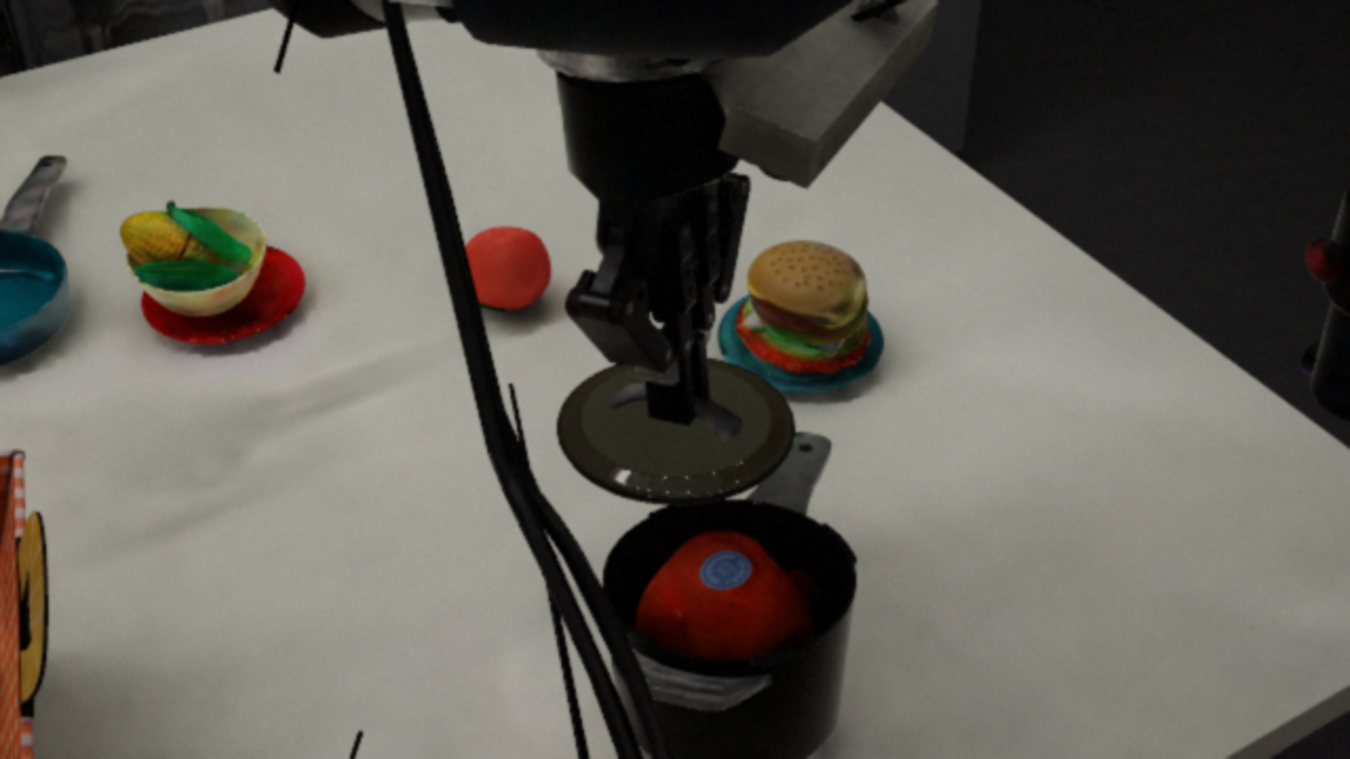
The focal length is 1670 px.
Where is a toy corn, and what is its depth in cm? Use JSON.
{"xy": [165, 262], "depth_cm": 98.5}
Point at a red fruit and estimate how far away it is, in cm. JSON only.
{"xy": [503, 283], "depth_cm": 99.3}
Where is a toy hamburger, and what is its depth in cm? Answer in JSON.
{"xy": [798, 273], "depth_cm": 95.2}
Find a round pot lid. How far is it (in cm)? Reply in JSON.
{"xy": [739, 420], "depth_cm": 77.1}
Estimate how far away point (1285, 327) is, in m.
2.27
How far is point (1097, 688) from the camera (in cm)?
81.0
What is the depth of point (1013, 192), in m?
2.51
